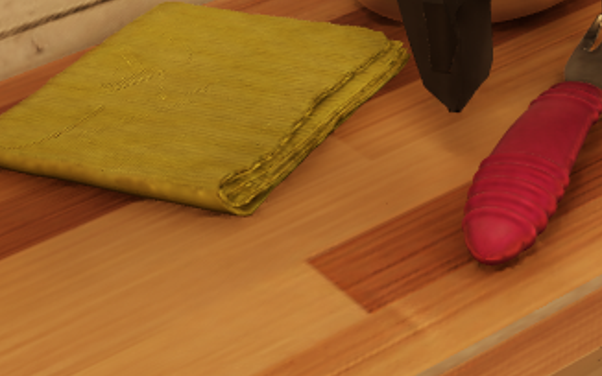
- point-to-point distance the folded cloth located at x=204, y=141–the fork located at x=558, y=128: 0.103 metres
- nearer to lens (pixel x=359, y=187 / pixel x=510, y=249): Pixel x=510, y=249
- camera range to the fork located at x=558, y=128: 0.330 metres
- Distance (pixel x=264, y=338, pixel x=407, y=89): 0.123 metres
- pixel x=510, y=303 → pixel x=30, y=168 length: 0.157 metres
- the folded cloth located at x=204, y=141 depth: 0.369 metres
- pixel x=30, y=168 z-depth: 0.378 metres
